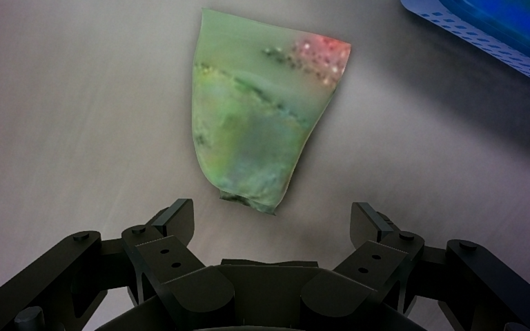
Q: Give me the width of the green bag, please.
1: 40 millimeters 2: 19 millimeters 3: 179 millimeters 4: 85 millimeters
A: 4
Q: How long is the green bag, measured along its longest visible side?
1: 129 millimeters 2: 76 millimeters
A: 1
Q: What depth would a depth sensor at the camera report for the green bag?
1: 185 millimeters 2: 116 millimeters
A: 1
